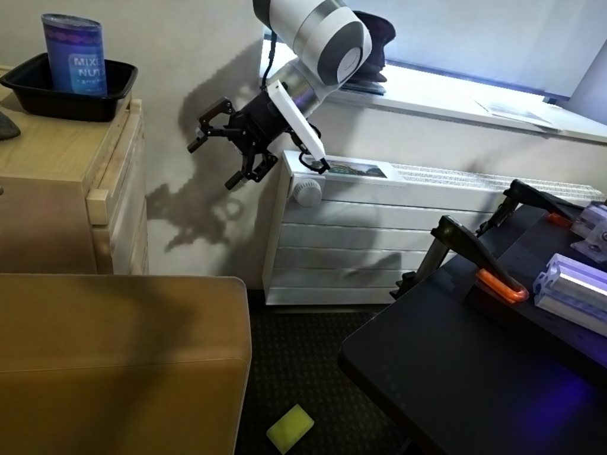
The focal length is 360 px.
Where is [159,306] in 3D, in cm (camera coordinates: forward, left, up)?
(31.2, 12.6, -7.0)

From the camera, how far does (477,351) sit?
29.3 cm

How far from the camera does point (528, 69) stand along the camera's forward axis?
1.308m

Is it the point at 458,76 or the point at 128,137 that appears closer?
the point at 128,137

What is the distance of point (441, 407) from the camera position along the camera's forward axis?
244mm

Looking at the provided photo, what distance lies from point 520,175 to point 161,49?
1084 millimetres

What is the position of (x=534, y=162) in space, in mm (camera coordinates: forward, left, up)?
(1115, -725, 204)

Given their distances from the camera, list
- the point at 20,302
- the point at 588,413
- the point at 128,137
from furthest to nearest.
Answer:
the point at 128,137 > the point at 20,302 > the point at 588,413

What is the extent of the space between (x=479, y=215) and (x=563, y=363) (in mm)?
799

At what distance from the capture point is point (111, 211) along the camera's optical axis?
1.445 feet

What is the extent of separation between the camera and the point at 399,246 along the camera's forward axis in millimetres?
1033

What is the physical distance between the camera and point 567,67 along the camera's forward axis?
1.335m

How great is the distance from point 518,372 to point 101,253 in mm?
463

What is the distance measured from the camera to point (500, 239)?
0.464m

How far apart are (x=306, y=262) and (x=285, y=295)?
13.7 cm

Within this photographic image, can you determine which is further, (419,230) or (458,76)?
(458,76)

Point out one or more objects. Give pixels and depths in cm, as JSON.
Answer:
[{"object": "yellow sponge", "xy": [302, 421], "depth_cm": 94.2}, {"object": "black dish", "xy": [37, 79], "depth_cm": 55.5}, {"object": "printed picture sheet", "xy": [514, 114], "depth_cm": 106.0}]

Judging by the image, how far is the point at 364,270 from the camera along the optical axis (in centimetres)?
106.1
